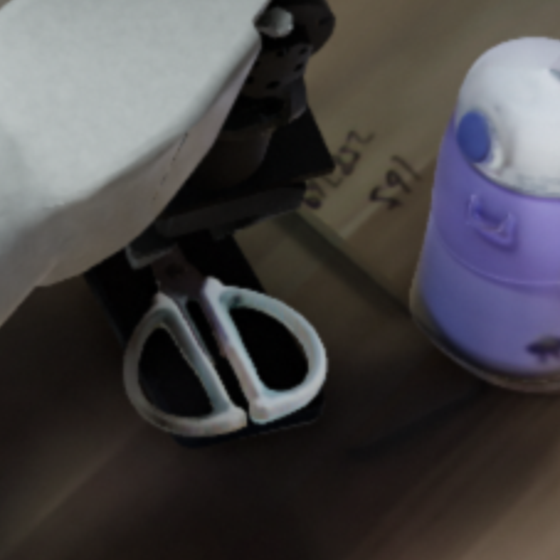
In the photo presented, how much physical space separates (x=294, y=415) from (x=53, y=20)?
1.090 ft

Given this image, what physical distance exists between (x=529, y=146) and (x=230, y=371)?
186mm

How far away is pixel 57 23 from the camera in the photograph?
6.322 ft

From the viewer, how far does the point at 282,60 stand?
6.558 feet

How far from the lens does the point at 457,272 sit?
2191mm

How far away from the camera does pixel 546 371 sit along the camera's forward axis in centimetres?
221.1

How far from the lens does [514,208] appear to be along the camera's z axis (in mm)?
2149

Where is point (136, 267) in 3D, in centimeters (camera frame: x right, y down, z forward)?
(-6.6, -0.6, 219.1)

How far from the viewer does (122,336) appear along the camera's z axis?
222.9 cm

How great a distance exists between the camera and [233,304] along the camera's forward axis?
2.236 meters

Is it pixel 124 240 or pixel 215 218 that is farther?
pixel 215 218

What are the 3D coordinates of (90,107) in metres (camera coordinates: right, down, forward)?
(-0.076, -0.069, 1.911)

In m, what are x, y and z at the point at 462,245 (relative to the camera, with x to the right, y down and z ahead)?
(0.083, -0.016, 2.175)

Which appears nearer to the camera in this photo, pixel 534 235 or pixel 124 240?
pixel 124 240

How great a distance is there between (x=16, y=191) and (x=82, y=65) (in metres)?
0.066

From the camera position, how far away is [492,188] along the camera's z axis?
2.151 metres

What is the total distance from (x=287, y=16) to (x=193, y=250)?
311mm

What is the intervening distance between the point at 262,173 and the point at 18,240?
0.831 ft

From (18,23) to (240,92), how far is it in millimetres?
164

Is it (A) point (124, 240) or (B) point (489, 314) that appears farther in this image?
(B) point (489, 314)

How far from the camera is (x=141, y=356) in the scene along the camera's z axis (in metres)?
2.218
